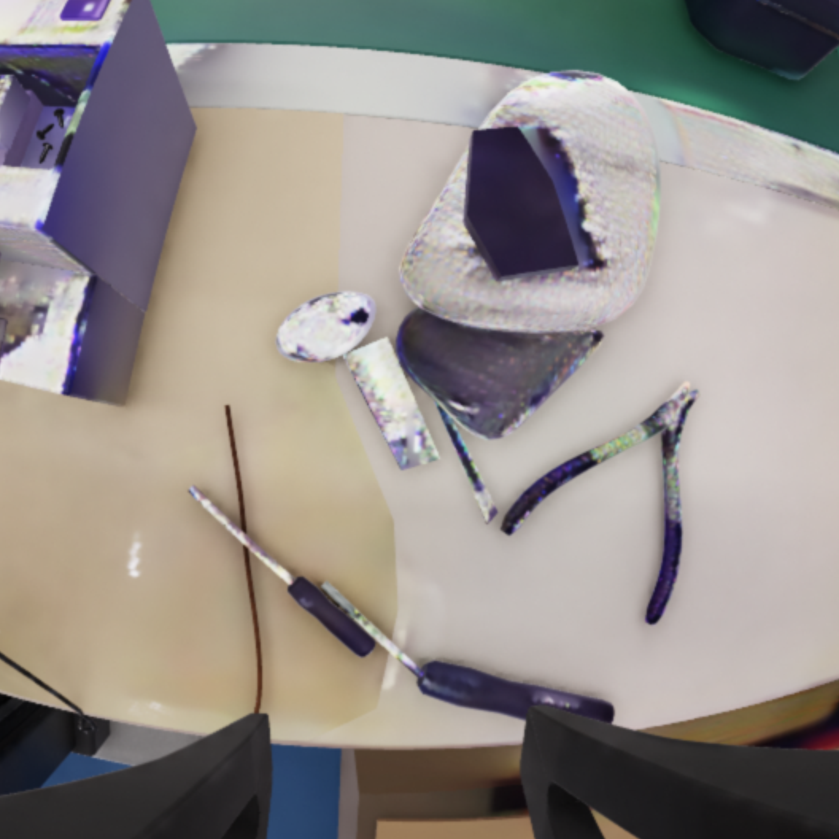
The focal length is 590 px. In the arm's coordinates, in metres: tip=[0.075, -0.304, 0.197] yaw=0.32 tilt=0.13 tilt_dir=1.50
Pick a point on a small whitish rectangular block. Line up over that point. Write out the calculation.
Small whitish rectangular block: pixel (401, 426)
Going straight down, the gripper lands at: (346, 539)
Offset right in the image ~ 0.028 m
Offset up in the image ~ 0.059 m
Image right, in the arm's axes = (cos(yaw), sin(yaw)) = (cos(0.32), sin(0.32)) = (0.949, 0.315)
Image up, in the arm's axes = (-sin(yaw), cos(yaw)) = (-0.315, 0.949)
Move = offset right * image right + offset up * image up = 0.028 * (0.949, 0.315) + 0.059 * (-0.315, 0.949) = (0.008, 0.065) m
Target = tip + move = (0.075, -0.304) + (0.008, 0.065) = (0.083, -0.239) m
Length of the move = sqrt(0.008**2 + 0.065**2) = 0.065 m
Lined up before moving (within 0.02 m)? 0.065 >= 0.02, so no
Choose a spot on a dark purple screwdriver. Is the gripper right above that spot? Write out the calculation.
Dark purple screwdriver: pixel (501, 692)
Going straight down, the gripper lands at: (346, 539)
Offset right in the image ~ 0.081 m
Offset up in the image ~ -0.086 m
Image right, in the arm's axes = (cos(yaw), sin(yaw)) = (cos(0.32), sin(0.32)) = (0.949, 0.315)
Image up, in the arm's axes = (-sin(yaw), cos(yaw)) = (-0.315, 0.949)
Move = offset right * image right + offset up * image up = 0.081 * (0.949, 0.315) + (-0.086) * (-0.315, 0.949) = (0.104, -0.056) m
Target = tip + move = (0.075, -0.304) + (0.104, -0.056) = (0.179, -0.360) m
Length of the move = sqrt(0.104**2 + (-0.056)**2) = 0.118 m
Lined up (within 0.02 m)? 0.118 >= 0.02, so no
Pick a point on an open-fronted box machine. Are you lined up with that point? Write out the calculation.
Open-fronted box machine: pixel (67, 282)
Going straight down, the gripper lands at: (346, 539)
Offset right in the image ~ -0.124 m
Offset up in the image ~ 0.117 m
Image right, in the arm's axes = (cos(yaw), sin(yaw)) = (cos(0.32), sin(0.32)) = (0.949, 0.315)
Image up, in the arm's axes = (-sin(yaw), cos(yaw)) = (-0.315, 0.949)
Move = offset right * image right + offset up * image up = -0.124 * (0.949, 0.315) + 0.117 * (-0.315, 0.949) = (-0.155, 0.072) m
Target = tip + move = (0.075, -0.304) + (-0.155, 0.072) = (-0.080, -0.232) m
Length of the move = sqrt((-0.155)**2 + 0.072**2) = 0.171 m
Lined up (within 0.02 m)? 0.171 >= 0.02, so no
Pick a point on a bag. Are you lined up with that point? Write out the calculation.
Bag: pixel (558, 154)
Going straight down, the gripper lands at: (346, 539)
Offset right in the image ~ 0.111 m
Offset up in the image ~ 0.199 m
Image right, in the arm's axes = (cos(yaw), sin(yaw)) = (cos(0.32), sin(0.32)) = (0.949, 0.315)
Image up, in the arm's axes = (-sin(yaw), cos(yaw)) = (-0.315, 0.949)
Move = offset right * image right + offset up * image up = 0.111 * (0.949, 0.315) + 0.199 * (-0.315, 0.949) = (0.043, 0.224) m
Target = tip + move = (0.075, -0.304) + (0.043, 0.224) = (0.118, -0.080) m
Length of the move = sqrt(0.043**2 + 0.224**2) = 0.228 m
Lined up (within 0.02 m)? 0.228 >= 0.02, so no
